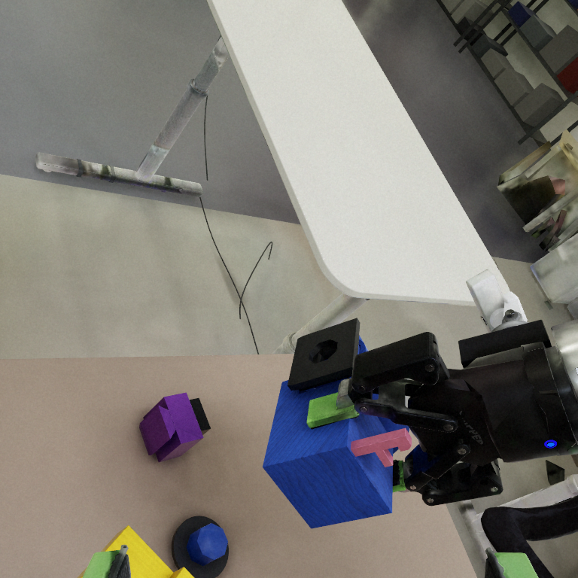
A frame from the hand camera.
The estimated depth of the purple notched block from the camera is 60.3 cm.
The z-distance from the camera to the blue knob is 58.2 cm.
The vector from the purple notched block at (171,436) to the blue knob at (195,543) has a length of 10.4 cm.
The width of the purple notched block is 6.9 cm.
